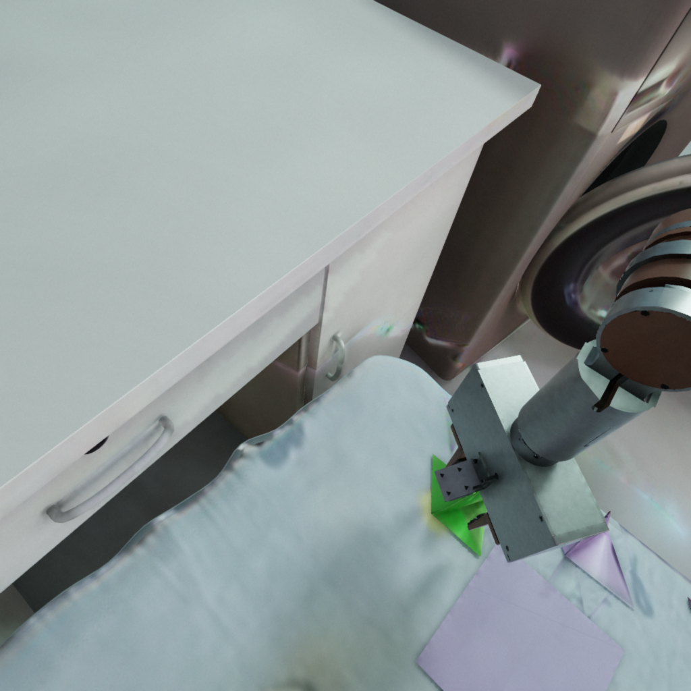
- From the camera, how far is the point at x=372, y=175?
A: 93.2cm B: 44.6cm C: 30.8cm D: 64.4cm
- B
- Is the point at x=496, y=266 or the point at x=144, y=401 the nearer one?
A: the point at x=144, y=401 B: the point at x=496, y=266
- A
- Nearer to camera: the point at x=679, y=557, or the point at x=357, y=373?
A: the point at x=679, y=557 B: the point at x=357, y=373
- B
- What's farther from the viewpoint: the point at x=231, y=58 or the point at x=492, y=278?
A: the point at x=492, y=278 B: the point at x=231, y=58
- A
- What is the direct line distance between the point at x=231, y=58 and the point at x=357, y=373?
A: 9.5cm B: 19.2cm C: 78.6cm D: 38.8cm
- D
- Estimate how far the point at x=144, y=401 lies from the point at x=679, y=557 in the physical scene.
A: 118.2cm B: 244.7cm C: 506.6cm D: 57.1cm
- A
